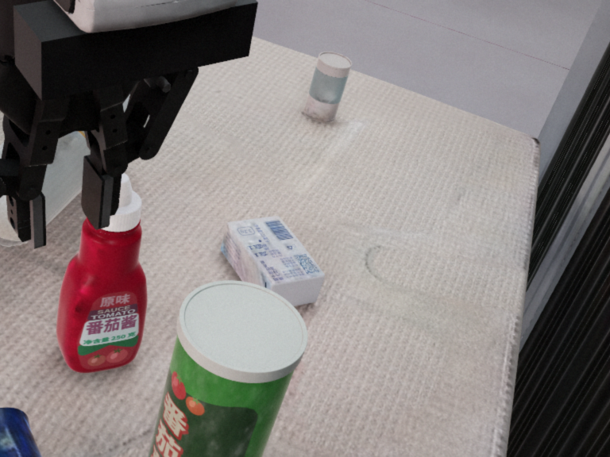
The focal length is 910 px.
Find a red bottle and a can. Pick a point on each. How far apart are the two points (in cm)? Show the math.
Red bottle: pixel (100, 336), depth ≈ 68.0 cm
Can: pixel (327, 78), depth ≈ 108.2 cm
Gap across the image ≈ 32.5 cm
Depth gap = 108.2 - 68.0 = 40.2 cm
Straight-line distance = √(gap across the image² + depth gap²) = √(32.5² + 40.2²) = 51.7 cm
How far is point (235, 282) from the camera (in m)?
0.503
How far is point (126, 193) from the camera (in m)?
0.627
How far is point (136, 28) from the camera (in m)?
0.333
